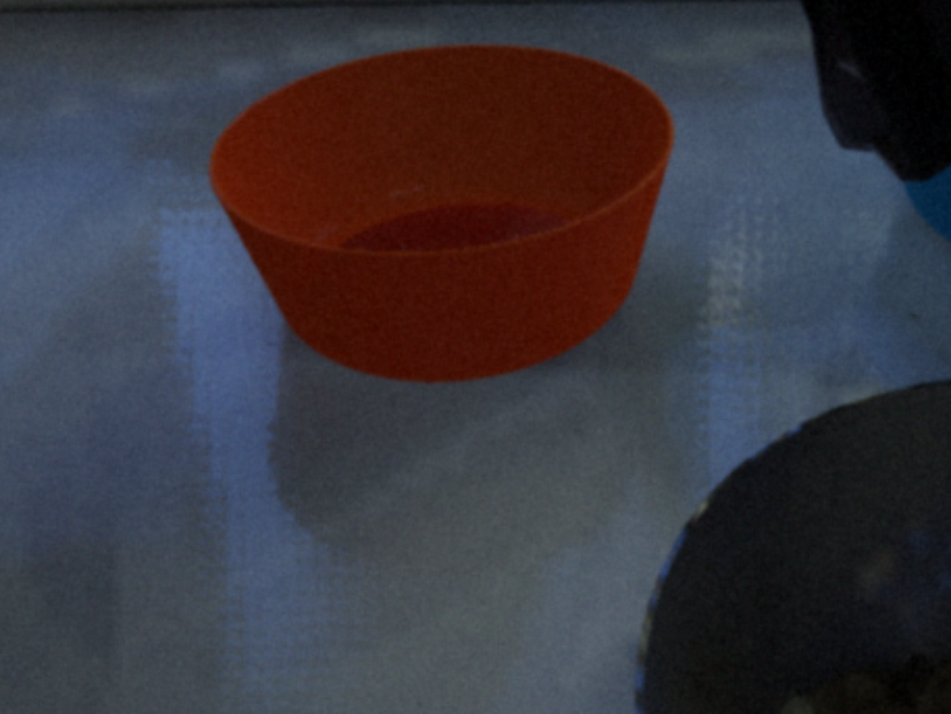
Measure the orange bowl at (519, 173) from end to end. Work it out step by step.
Real span: about 10.0 cm
Edges: (226, 214), (653, 214)
Span in the image = 653 - 226 = 427 px
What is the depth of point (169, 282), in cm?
33.8
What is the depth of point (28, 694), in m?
0.218
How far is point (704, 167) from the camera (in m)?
0.392
